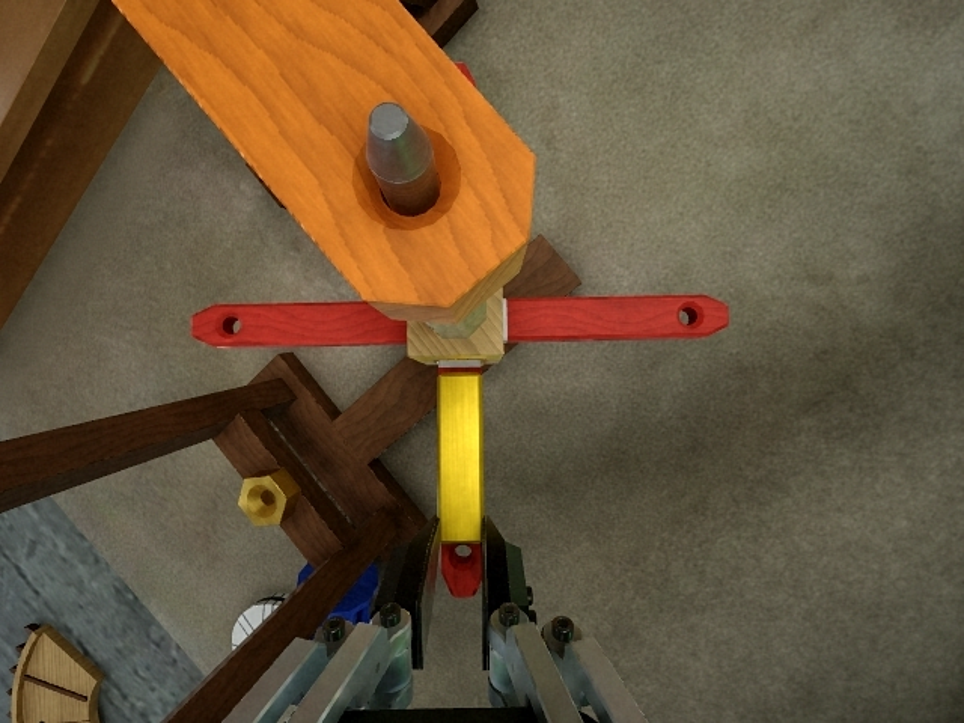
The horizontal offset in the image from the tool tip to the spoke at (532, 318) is 1.1 inches right.
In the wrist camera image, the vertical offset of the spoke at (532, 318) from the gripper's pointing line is 3.1 inches up.
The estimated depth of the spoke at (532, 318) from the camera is 7.4 inches.
